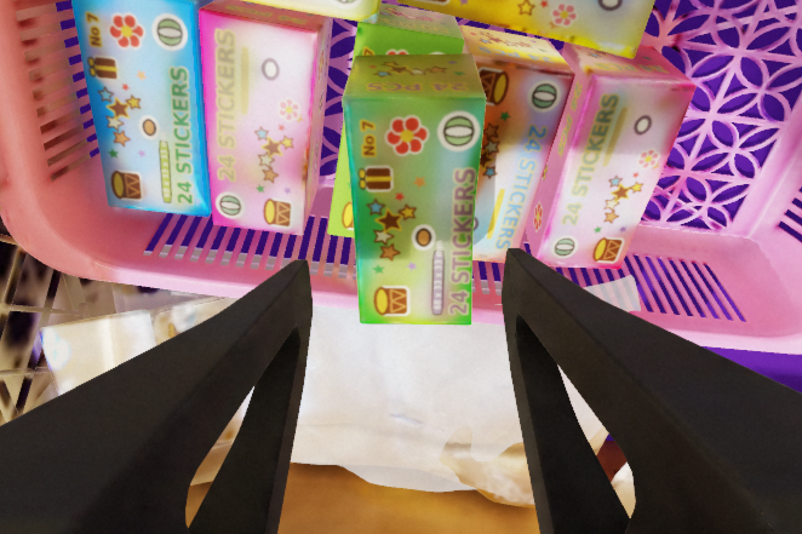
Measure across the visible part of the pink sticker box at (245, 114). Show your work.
Actual span ≈ 3.8 cm
Endpoints: (204, 111), (323, 121)
Span in the image = √((323 - 204)² + (121 - 111)²) = 119 px
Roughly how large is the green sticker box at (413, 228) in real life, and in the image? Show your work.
Actual span ≈ 7.1 cm
Endpoints: (413, 54), (413, 324)
Span in the image = 324 - 54 = 270 px
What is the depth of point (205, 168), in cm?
15.7
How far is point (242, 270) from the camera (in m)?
0.17
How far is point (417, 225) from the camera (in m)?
0.13
